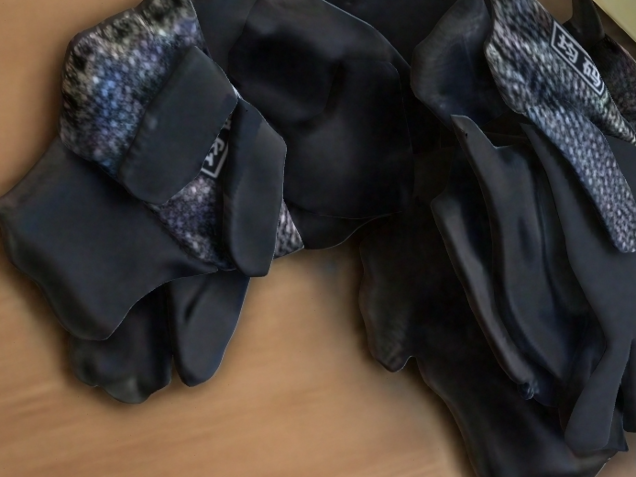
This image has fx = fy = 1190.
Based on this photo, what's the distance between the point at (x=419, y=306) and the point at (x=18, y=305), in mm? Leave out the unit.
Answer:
182
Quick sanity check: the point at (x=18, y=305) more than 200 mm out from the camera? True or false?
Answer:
true
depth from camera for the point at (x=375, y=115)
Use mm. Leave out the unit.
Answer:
545
